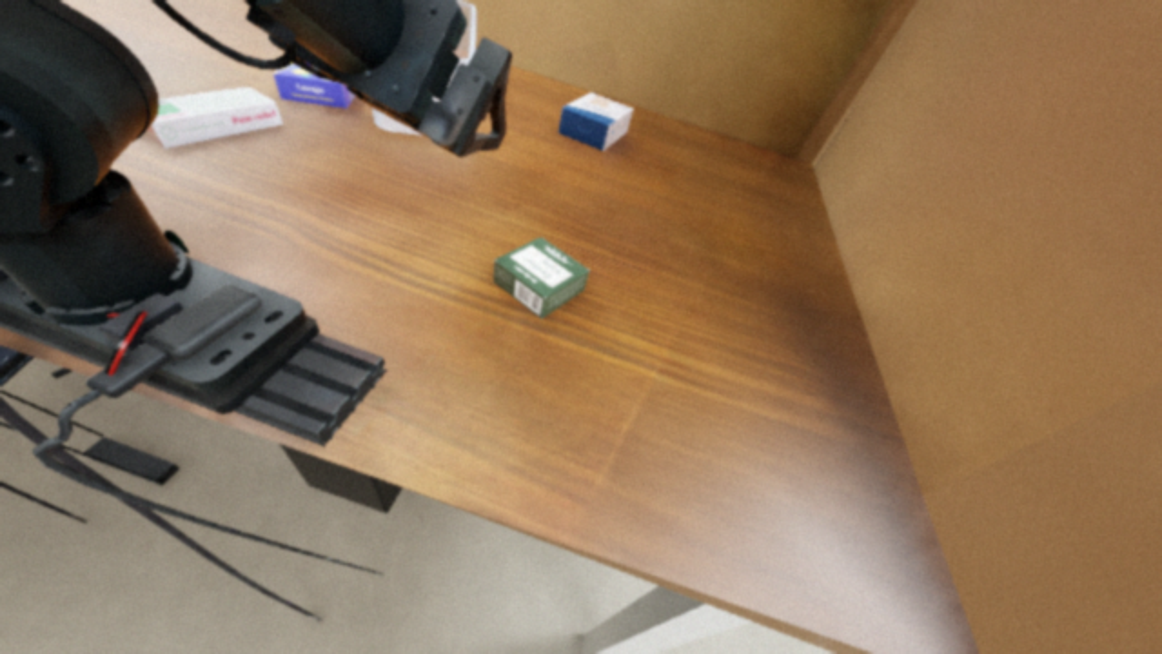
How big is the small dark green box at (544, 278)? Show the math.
Actual size ≈ 6.9 cm
Endpoints: (510, 252), (571, 299)
Size in the image = sqrt((571 - 510)^2 + (299 - 252)^2) = 77 px
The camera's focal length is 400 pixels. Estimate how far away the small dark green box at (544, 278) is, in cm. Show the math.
Depth = focal length * actual size / size in the image = 400 * 6.9 / 77 = 35.8 cm
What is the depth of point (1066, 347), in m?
0.245
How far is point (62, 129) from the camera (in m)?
0.159
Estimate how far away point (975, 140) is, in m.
0.374
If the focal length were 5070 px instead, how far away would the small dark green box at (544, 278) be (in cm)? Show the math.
Depth = focal length * actual size / size in the image = 5070 * 6.9 / 77 = 454.3 cm
